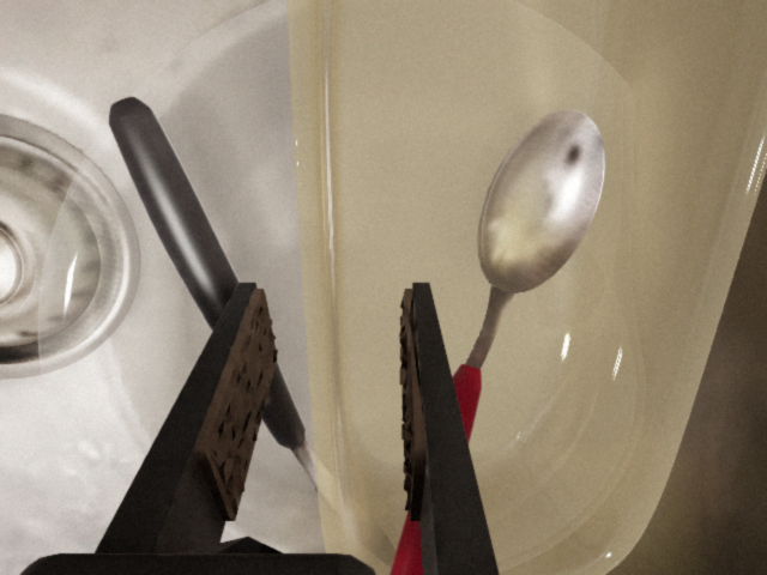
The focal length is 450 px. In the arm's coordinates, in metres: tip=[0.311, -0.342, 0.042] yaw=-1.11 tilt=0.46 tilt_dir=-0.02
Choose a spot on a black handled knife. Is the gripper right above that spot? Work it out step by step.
Black handled knife: at (200, 268)
Going straight down, the gripper lands at: (334, 318)
Offset right in the image ≈ -0.035 m
Offset up in the image ≈ 0.013 m
Image right, in the arm's axes = (cos(yaw), sin(yaw)) = (cos(-1.11), sin(-1.11)) = (0.445, -0.896)
Image up, in the arm's axes = (-sin(yaw), cos(yaw)) = (0.896, 0.445)
Move = offset right × image right + offset up × image up = -0.035 × (0.445, -0.896) + 0.013 × (0.896, 0.445) = (-0.004, 0.037) m
Goal = tip + move = (0.311, -0.342) + (-0.004, 0.037) = (0.307, -0.305) m
Distance to move = √((-0.004)² + 0.037²) = 0.037 m
Lined up (within 0.02 m)? 0.037 ≥ 0.02, so no
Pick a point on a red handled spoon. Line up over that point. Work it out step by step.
Red handled spoon: at (537, 197)
Going straight down, the gripper lands at: (334, 318)
Offset right in the image ≈ 0.069 m
Offset up in the image ≈ 0.031 m
Image right, in the arm's axes = (cos(yaw), sin(yaw)) = (cos(-1.11), sin(-1.11)) = (0.445, -0.896)
Image up, in the arm's axes = (-sin(yaw), cos(yaw)) = (0.896, 0.445)
Move = offset right × image right + offset up × image up = 0.069 × (0.445, -0.896) + 0.031 × (0.896, 0.445) = (0.058, -0.048) m
Goal = tip + move = (0.311, -0.342) + (0.058, -0.048) = (0.369, -0.390) m
Distance to move = √(0.058² + (-0.048)²) = 0.075 m
Already lined up (within 0.02 m)? 0.075 ≥ 0.02, so no
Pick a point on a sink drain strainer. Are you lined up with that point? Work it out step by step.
Sink drain strainer: at (29, 133)
Going straight down, the gripper lands at: (334, 318)
Offset right in the image ≈ -0.086 m
Offset up in the image ≈ 0.050 m
Image right, in the arm's axes = (cos(yaw), sin(yaw)) = (cos(-1.11), sin(-1.11)) = (0.445, -0.896)
Image up, in the arm's axes = (-sin(yaw), cos(yaw)) = (0.896, 0.445)
Move = offset right × image right + offset up × image up = -0.086 × (0.445, -0.896) + 0.050 × (0.896, 0.445) = (0.007, 0.099) m
Goal = tip + move = (0.311, -0.342) + (0.007, 0.099) = (0.318, -0.243) m
Distance to move = √(0.007² + 0.099²) = 0.099 m
Lined up (within 0.02 m)? 0.099 ≥ 0.02, so no
